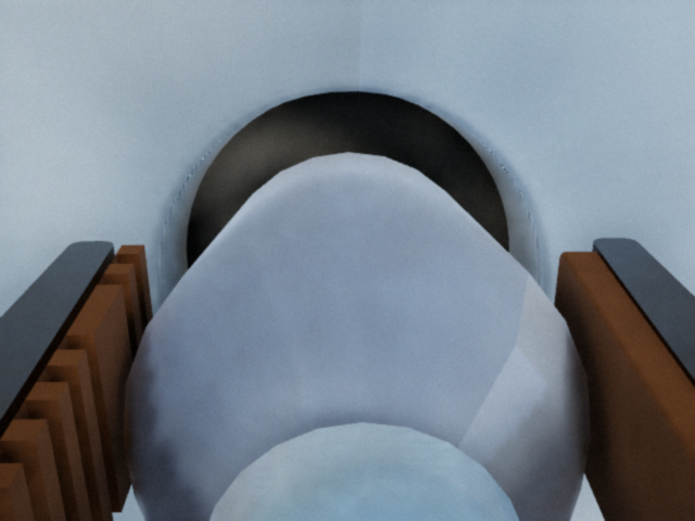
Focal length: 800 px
pixel x=51, y=0 distance from viewpoint = 9.8 centimetres
pixel x=520, y=230 or pixel x=57, y=307 in front = Pixel x=57, y=307
depth at pixel x=112, y=474 = 6.1 centimetres
